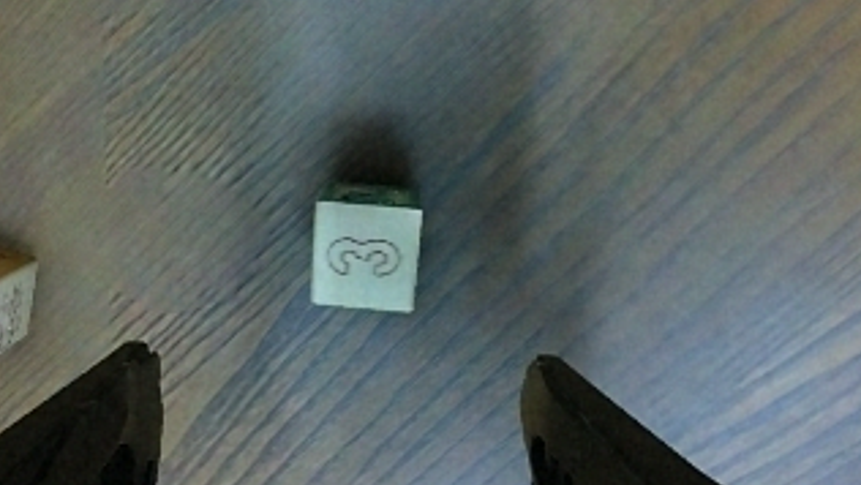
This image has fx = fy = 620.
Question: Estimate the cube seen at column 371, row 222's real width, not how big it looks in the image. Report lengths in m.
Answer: 0.029 metres

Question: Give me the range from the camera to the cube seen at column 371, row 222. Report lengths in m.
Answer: 0.168 metres

